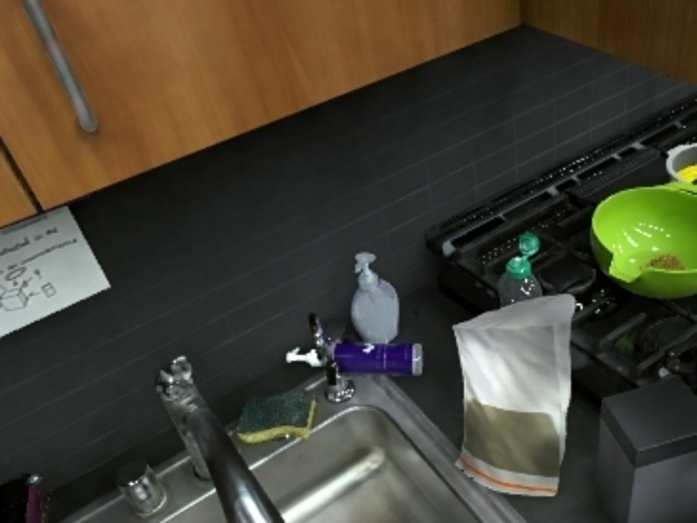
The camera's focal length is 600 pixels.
| distance camera to the clear dish soap bottle @ (510, 283) (cm) | 73.6 |
| Euclidean the spot at (352, 132)–the spot at (696, 138) (cm) | 75.3 |
| the spot at (665, 92) depth (from camera) (cm) | 121.1 |
| the spot at (379, 430) depth (cm) | 90.6 |
| the spot at (163, 413) camera depth (cm) | 92.6 |
| the spot at (696, 138) depth (from camera) (cm) | 116.4 |
| nearest pick (the spot at (491, 33), the spot at (352, 132)) | spot at (491, 33) |
